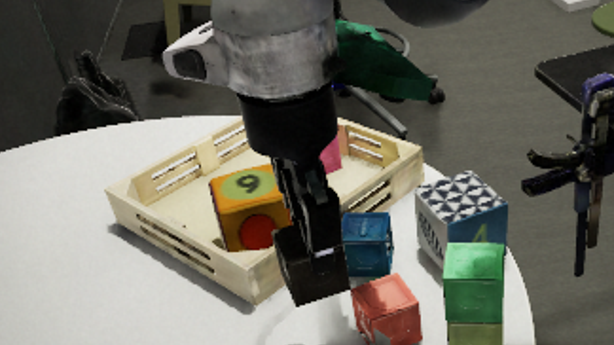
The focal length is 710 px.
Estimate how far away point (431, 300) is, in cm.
78.0
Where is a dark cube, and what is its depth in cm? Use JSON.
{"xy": [296, 279], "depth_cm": 64.1}
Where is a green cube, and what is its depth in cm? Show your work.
Pixel: (474, 287)
Edges: (472, 242), (472, 321)
Size in the image = 321 - 242 = 79 px
Real size ~ 7.5 cm
Distance = focal length * real size / size in the image = 710 * 7.5 / 79 = 67.4 cm
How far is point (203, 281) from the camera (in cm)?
83.5
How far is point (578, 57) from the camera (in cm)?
110.0
